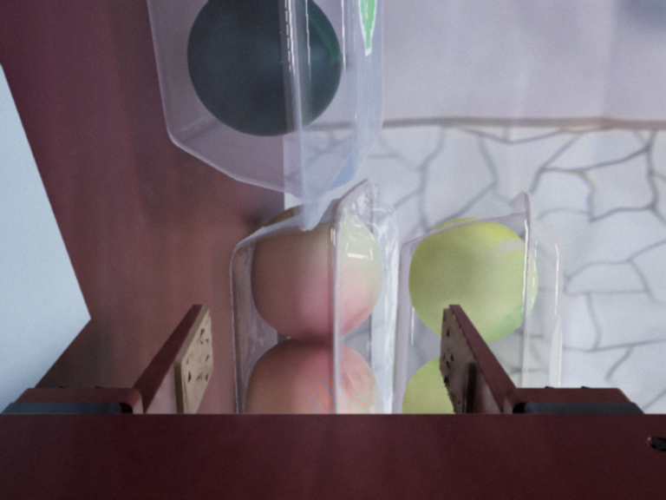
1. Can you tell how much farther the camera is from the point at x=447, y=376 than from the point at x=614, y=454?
8.2 centimeters
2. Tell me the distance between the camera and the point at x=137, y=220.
22.6 centimeters
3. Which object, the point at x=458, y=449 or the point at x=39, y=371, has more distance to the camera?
the point at x=39, y=371
